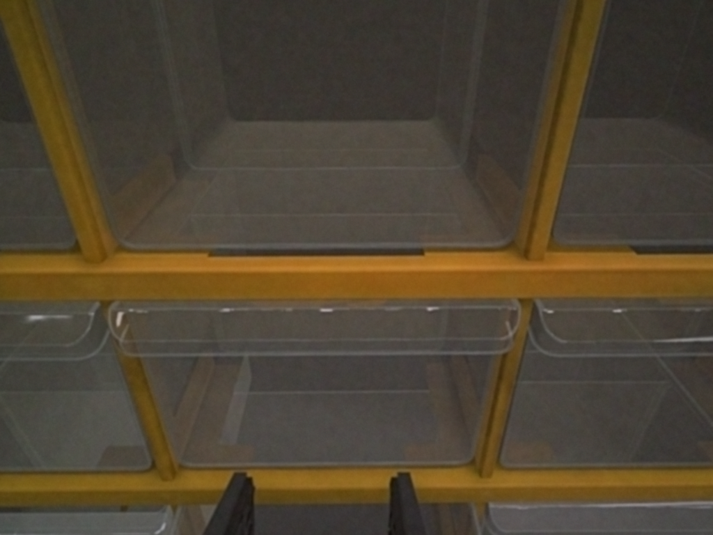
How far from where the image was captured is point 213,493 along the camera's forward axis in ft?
0.577

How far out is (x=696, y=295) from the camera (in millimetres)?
131

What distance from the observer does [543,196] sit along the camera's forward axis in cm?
11.9

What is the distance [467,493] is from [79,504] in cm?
14.8

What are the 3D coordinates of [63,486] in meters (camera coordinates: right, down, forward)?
(-0.110, 0.082, 0.175)

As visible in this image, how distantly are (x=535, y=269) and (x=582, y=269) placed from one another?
0.041 feet

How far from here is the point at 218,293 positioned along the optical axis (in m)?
0.129

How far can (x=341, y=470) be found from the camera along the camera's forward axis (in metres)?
0.181

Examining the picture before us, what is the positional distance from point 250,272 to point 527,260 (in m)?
0.075

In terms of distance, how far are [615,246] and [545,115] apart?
0.153ft

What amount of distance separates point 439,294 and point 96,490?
148mm

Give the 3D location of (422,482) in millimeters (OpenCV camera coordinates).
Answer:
(25, 81, 177)

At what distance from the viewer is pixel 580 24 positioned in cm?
9.9

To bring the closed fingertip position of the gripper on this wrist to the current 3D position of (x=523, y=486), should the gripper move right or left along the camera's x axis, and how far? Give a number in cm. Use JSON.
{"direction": "right", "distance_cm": 7.3}

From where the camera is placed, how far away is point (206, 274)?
126 millimetres

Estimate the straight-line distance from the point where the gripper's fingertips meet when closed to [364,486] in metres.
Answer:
0.031

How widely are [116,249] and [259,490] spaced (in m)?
0.102

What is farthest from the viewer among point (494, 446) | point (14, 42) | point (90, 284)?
point (494, 446)

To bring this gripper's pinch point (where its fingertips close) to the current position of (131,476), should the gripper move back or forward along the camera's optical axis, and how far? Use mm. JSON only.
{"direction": "forward", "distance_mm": 30}

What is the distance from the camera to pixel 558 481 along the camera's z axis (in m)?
0.177

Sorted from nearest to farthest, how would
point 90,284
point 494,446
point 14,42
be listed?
point 14,42
point 90,284
point 494,446

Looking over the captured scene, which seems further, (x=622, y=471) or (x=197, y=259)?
(x=622, y=471)

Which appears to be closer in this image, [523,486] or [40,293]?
[40,293]

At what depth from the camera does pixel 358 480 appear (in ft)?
0.582

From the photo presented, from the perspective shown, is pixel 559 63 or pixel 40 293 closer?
pixel 559 63

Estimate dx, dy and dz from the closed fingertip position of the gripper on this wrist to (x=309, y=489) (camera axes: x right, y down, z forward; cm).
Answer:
(-0.7, 0.7, 2.7)

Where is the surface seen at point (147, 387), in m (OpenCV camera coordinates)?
(-0.069, 0.040, 0.156)
